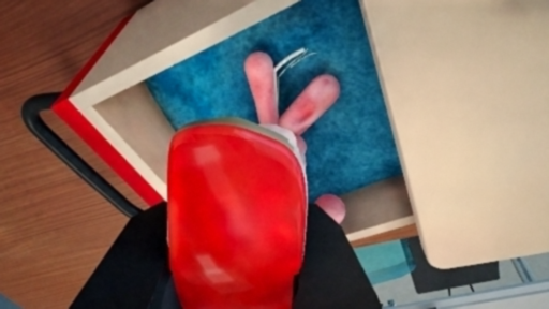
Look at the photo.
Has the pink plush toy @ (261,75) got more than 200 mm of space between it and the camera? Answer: No.
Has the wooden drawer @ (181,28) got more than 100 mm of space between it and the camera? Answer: Yes.
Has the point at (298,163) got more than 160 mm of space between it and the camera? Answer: No.
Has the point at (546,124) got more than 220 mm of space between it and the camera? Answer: No.
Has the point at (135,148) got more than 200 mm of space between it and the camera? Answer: No.
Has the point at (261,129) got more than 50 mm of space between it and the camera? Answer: Yes.
